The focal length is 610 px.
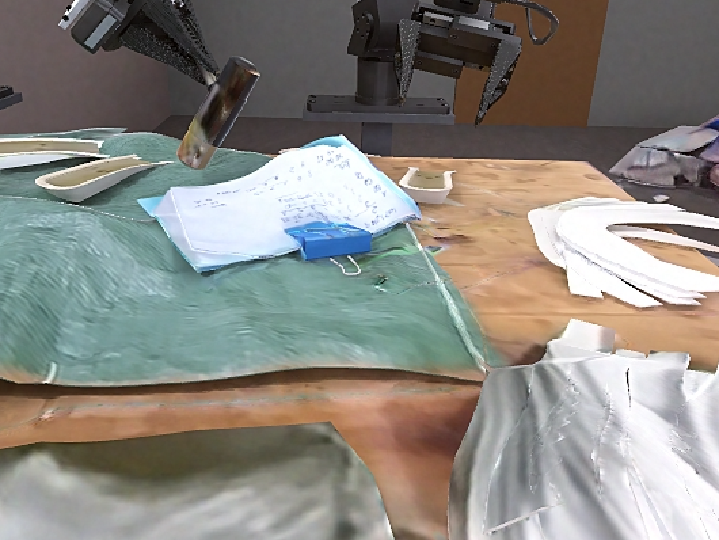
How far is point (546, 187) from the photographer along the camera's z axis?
0.622 meters

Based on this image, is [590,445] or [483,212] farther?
[483,212]

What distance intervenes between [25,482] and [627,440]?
207 millimetres

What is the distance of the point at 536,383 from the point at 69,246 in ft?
0.994

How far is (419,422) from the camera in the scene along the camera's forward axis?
11.75 inches

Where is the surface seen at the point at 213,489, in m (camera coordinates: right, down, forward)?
(-0.049, 0.074, 0.214)

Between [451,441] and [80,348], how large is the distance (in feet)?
0.660

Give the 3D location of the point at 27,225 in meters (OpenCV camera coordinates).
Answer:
(-0.223, -0.030, 0.413)

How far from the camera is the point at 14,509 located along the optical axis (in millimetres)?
204

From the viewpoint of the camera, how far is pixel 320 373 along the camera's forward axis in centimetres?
33.0

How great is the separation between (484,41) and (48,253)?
423mm

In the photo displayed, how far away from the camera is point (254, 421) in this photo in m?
0.296

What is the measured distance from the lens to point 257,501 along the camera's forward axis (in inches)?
8.16

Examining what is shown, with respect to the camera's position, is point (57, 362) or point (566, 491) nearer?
point (566, 491)

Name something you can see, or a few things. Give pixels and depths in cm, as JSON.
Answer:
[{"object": "white strips", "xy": [585, 221], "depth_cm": 51.0}]

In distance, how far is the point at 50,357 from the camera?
32.0 cm

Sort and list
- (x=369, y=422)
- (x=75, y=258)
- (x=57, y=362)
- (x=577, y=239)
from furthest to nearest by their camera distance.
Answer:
(x=577, y=239)
(x=75, y=258)
(x=57, y=362)
(x=369, y=422)

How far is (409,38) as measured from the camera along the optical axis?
571mm
